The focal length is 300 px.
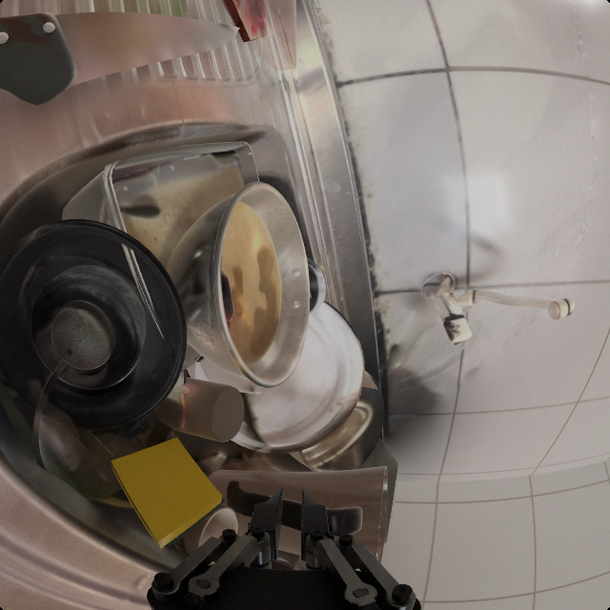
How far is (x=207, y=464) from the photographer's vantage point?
361mm

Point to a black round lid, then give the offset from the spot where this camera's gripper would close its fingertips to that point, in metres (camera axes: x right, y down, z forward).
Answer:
[94, 288], offset (-0.121, -0.134, -0.021)

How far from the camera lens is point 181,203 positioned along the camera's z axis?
0.226m

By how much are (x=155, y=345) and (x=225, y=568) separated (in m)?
0.153

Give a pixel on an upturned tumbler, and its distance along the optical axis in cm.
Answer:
[214,408], 24.8 cm

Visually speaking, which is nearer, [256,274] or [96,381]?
[96,381]

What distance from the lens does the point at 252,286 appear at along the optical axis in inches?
9.78

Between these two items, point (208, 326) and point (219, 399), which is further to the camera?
point (219, 399)

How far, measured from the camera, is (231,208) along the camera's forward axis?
17.4 centimetres

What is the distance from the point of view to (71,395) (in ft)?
0.534

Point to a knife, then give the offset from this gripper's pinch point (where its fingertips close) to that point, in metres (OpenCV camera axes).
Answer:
[134,32], offset (-0.088, -0.278, -0.074)

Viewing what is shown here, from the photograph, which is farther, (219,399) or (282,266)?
(282,266)

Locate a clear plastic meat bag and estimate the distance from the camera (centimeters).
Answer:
(275,36), 23.1 centimeters

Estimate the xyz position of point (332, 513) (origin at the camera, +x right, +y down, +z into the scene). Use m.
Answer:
(0.024, 0.187, 0.219)

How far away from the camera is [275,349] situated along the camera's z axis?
0.284 m

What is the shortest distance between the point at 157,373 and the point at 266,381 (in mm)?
80

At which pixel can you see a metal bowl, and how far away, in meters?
(255, 253), 0.260 meters

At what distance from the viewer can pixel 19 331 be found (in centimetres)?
13.7

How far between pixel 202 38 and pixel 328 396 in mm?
389

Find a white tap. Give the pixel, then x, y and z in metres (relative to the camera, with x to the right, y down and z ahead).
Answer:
[454, 326], at (0.224, 0.032, 0.404)

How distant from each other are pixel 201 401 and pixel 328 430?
0.139m

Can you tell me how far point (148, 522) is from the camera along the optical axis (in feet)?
0.541

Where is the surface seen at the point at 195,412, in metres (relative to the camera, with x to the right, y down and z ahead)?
(-0.101, 0.099, 0.248)
